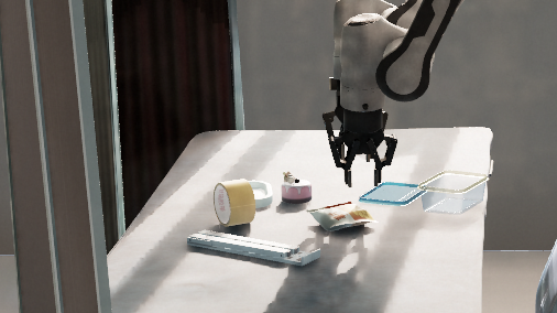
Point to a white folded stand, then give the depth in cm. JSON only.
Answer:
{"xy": [206, 238], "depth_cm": 331.4}

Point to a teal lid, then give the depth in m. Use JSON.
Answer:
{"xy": [394, 191], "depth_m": 3.654}

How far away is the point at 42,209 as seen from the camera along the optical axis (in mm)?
2907

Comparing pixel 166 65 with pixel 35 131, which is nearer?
pixel 35 131

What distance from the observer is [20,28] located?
9.538ft

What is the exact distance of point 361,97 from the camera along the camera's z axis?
329.8cm

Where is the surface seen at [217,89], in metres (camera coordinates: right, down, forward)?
(-0.151, -0.165, 4.270)

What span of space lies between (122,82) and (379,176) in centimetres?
103.7

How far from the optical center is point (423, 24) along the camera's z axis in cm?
315.7

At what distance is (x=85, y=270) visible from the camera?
8.123 ft

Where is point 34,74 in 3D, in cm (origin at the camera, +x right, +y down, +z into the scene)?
(-38.9, -13.1, 274.6)

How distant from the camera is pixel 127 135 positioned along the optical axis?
4.266 m

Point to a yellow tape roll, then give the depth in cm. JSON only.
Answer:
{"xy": [236, 205], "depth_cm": 342.0}

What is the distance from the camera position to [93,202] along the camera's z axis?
7.546 ft

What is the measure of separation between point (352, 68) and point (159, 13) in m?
1.035

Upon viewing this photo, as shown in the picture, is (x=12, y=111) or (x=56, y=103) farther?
(x=12, y=111)

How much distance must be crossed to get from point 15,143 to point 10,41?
0.203 metres

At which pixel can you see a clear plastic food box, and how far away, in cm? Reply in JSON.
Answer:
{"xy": [446, 184], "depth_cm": 359.9}

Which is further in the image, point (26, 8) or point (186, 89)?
point (186, 89)

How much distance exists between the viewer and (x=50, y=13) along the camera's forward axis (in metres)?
2.508

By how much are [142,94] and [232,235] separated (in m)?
0.995
